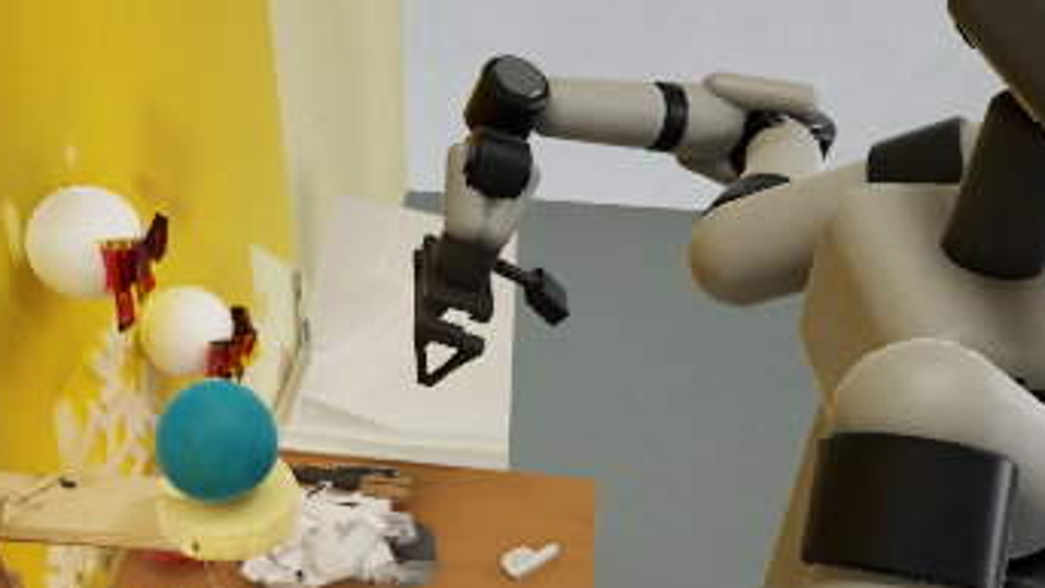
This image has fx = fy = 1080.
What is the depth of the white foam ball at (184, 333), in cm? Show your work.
Physical size ≈ 9.8 cm
Edge pixels: (166, 371), (206, 289)
Size in pixels = sqrt((206 - 166)^2 + (371 - 289)^2) = 91 px
Distance = focal length * physical size / size in pixels = 1080 * 9.8 / 91 = 116.3 cm
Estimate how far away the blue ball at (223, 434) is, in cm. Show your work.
Physical size ≈ 8.1 cm
Edge pixels: (171, 487), (258, 399)
Size in pixels = sqrt((258 - 171)^2 + (487 - 399)^2) = 124 px
Distance = focal length * physical size / size in pixels = 1080 * 8.1 / 124 = 70.5 cm
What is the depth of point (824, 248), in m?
0.71
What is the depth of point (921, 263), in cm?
62.8
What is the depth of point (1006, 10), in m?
0.57
